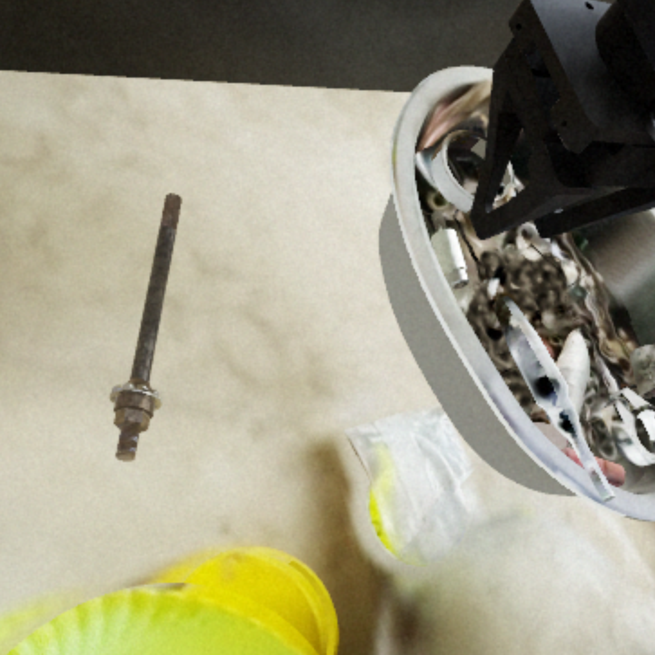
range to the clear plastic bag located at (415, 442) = 16.5 inches
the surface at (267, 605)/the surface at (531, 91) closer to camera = the surface at (531, 91)
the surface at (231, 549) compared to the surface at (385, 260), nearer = the surface at (231, 549)
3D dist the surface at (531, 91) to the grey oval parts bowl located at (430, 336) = 6.1 inches
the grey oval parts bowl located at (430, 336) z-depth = 16.0 inches
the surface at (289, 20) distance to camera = 15.8 inches
